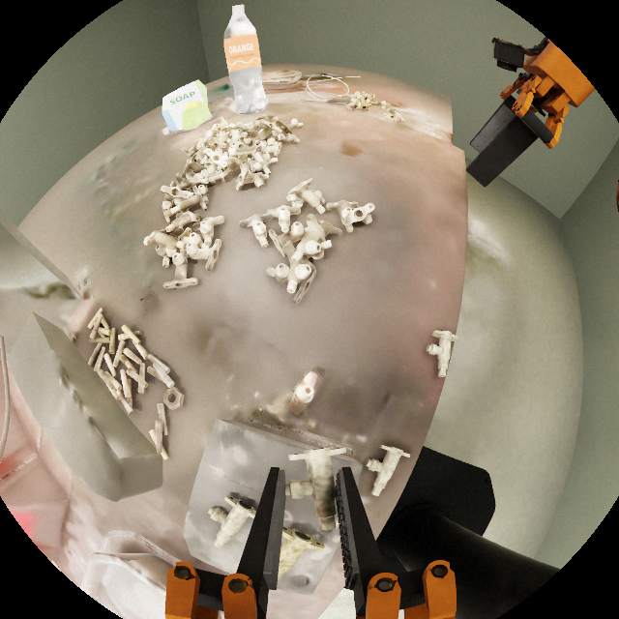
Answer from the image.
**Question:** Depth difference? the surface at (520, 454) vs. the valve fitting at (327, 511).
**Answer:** 70.4 centimeters.

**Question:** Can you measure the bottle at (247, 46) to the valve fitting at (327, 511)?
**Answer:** 79.3 centimeters.

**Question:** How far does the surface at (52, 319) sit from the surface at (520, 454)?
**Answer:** 175.5 centimeters.

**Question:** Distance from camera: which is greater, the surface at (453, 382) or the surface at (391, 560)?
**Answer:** The surface at (453, 382).

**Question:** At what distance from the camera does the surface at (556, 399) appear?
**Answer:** 90.8 centimeters.

